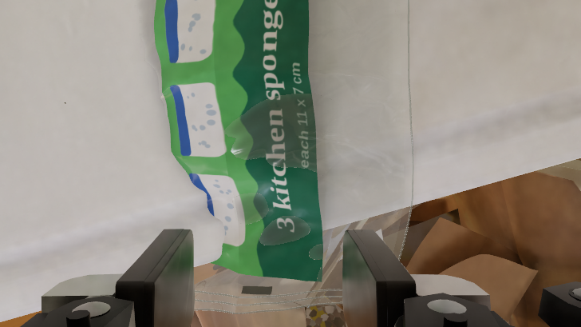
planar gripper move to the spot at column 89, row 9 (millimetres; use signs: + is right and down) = [-63, -73]
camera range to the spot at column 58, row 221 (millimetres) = 166
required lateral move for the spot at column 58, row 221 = left
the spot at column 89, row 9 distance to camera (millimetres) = 158
